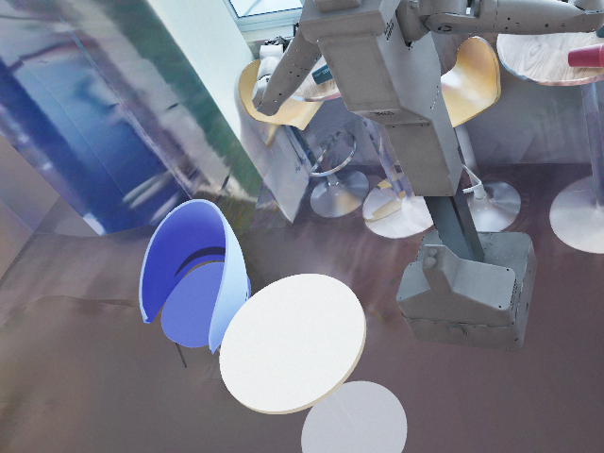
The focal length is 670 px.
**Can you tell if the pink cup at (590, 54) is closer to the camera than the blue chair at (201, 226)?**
yep

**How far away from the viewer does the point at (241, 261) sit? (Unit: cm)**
307 cm

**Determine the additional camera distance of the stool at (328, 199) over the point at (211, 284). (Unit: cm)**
62 cm

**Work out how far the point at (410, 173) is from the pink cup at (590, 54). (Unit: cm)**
73 cm

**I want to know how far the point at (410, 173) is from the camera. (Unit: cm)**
255 cm

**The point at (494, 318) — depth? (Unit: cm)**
273 cm

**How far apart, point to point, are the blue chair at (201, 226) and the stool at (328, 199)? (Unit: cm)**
93 cm

